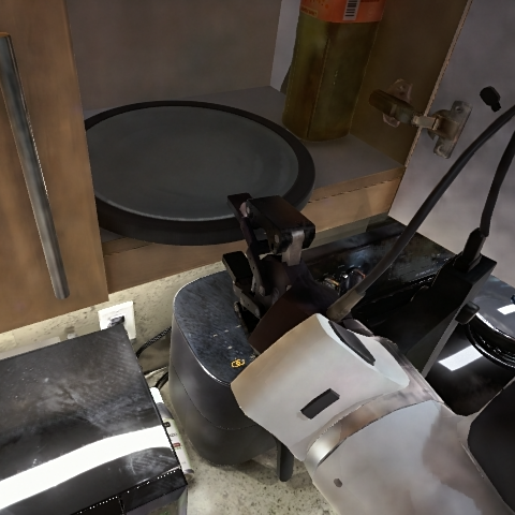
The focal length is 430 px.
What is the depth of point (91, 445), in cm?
62.2
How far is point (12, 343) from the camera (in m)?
0.800
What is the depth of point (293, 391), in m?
0.213
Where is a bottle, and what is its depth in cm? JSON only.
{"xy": [318, 67], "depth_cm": 51.2}
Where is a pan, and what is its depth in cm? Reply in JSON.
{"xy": [500, 343], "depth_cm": 104.7}
